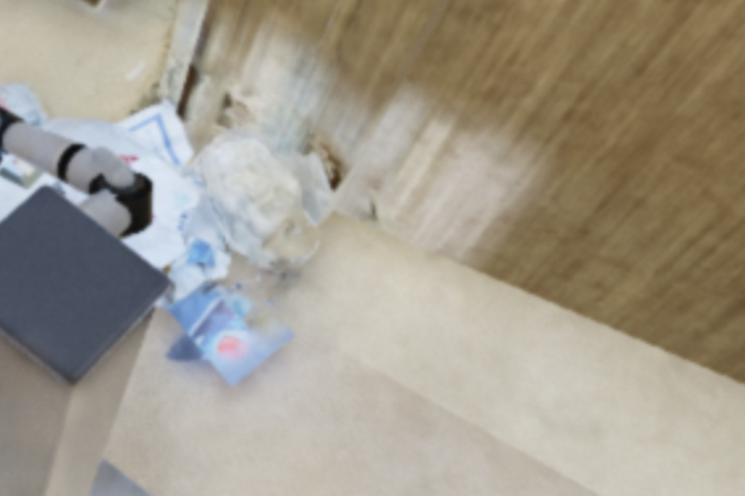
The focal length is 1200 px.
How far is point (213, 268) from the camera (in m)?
2.22
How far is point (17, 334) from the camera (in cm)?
86.5
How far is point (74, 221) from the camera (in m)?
0.92
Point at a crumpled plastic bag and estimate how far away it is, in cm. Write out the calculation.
Location: (258, 206)
Opposite edges: (210, 142), (299, 264)
Size in pixels = sqrt((299 - 210)^2 + (264 - 142)^2) = 151 px
True size: about 28.7 cm
Distance from the camera = focal length * true size / size in pixels = 1200 * 28.7 / 151 = 228.1 cm
